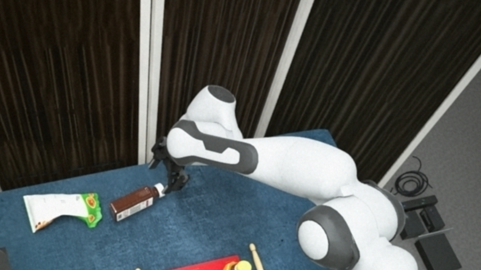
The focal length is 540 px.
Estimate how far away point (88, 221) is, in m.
1.46
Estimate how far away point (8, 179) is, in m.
1.81
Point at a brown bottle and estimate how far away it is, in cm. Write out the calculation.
Location: (125, 204)
Edge pixels: (110, 214), (157, 190)
Size in the image = sqrt((157 - 110)^2 + (214 - 190)^2) = 53 px
Real size: about 14.6 cm
Distance = focal length * real size / size in the image = 540 * 14.6 / 53 = 148.8 cm
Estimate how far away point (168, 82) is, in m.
1.48
